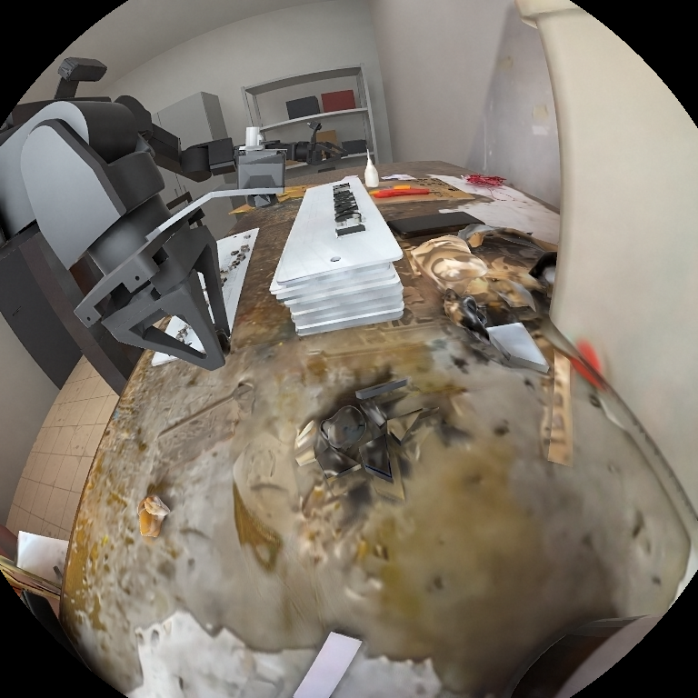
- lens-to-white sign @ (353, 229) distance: 0.29m.
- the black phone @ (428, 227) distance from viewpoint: 0.43m.
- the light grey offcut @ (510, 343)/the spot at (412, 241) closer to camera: The light grey offcut @ (510, 343).
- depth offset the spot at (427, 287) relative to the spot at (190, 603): 0.21m.
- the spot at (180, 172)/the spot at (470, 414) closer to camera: The spot at (470, 414).
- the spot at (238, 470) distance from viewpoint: 0.19m.
